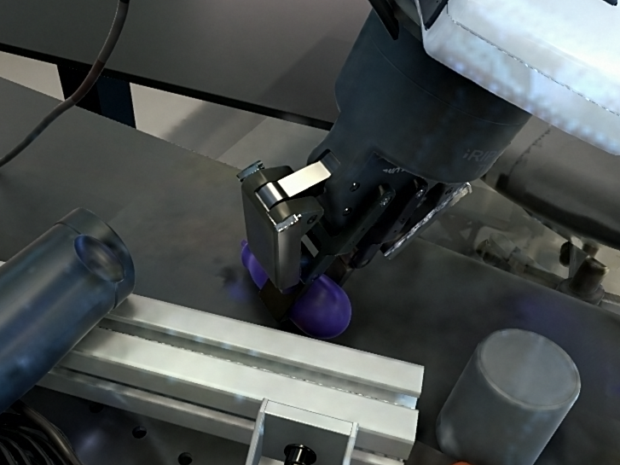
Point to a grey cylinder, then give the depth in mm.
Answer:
(501, 422), 240 mm

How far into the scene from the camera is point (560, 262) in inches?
58.25

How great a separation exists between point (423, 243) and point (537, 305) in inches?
3.26

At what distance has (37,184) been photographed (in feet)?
1.355

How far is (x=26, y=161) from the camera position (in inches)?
17.06

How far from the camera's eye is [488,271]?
0.380m

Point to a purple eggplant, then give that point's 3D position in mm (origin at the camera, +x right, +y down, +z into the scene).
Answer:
[310, 311], at (0, 41, 300)

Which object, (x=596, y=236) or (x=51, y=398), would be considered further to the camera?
(x=596, y=236)

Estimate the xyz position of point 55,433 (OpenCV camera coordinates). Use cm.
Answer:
(-9.6, 7.6, 21.4)

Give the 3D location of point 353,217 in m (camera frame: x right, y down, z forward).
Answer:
(0.019, -0.007, 0.259)

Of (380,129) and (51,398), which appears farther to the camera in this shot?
(51,398)

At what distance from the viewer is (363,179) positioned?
240 millimetres

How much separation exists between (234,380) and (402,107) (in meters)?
0.129

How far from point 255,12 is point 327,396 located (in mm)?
605

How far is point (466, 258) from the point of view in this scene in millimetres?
388

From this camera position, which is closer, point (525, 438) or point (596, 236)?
point (525, 438)

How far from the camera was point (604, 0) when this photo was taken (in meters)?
0.155

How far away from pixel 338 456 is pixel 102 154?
12.42 inches

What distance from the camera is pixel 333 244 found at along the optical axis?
26.8cm
